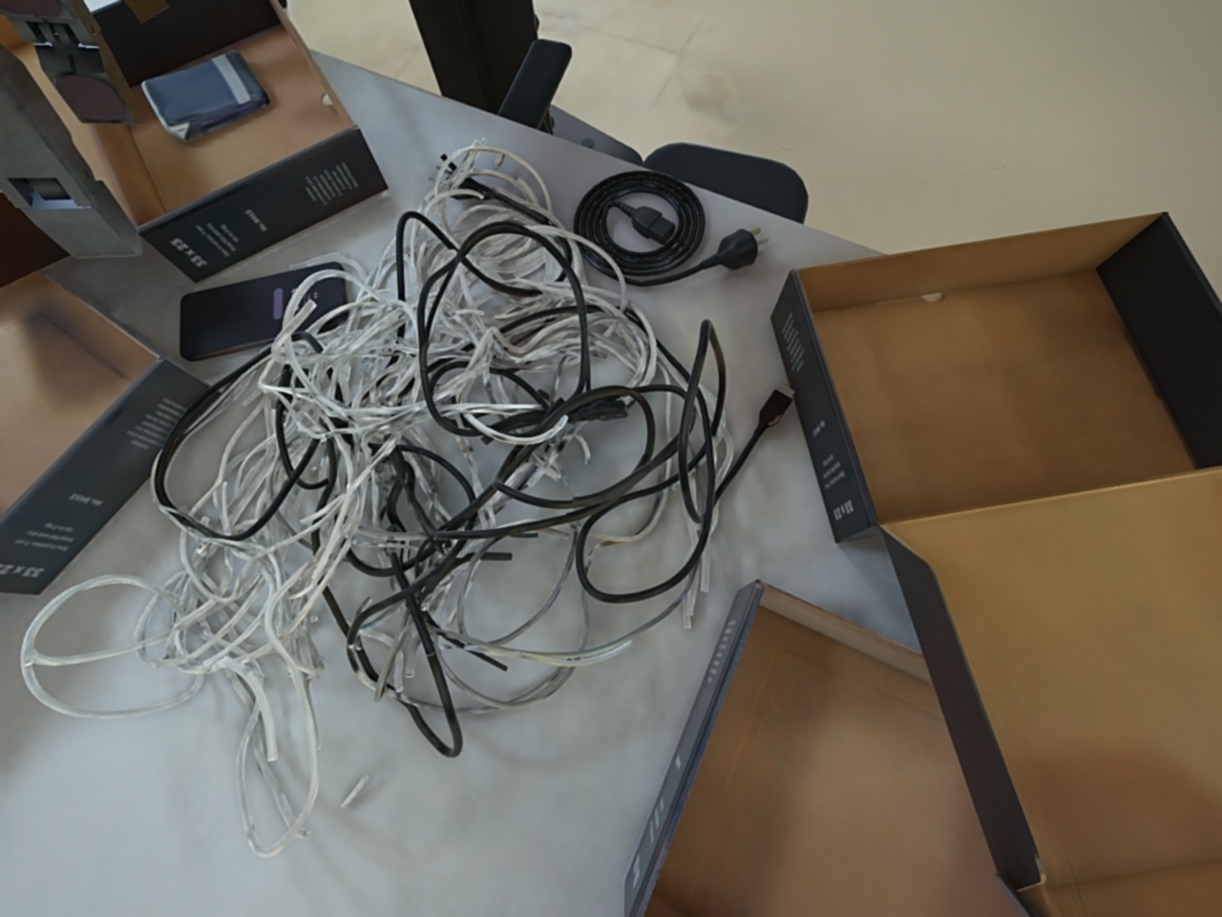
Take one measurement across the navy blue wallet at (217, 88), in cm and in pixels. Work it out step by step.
Actual size ≈ 11.9 cm
Opposite edges: (157, 115), (253, 73)
Apparent size = √((253 - 157)² + (115 - 73)²) = 105 px
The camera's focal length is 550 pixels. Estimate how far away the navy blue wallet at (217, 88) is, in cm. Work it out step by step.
Distance = focal length · actual size / apparent size = 550 · 11.9 / 105 = 62.3 cm
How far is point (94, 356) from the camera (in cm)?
57.0
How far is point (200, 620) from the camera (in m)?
0.47
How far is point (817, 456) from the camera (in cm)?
49.1
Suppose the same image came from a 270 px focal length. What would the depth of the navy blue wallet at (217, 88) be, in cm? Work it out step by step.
Distance = focal length · actual size / apparent size = 270 · 11.9 / 105 = 30.6 cm
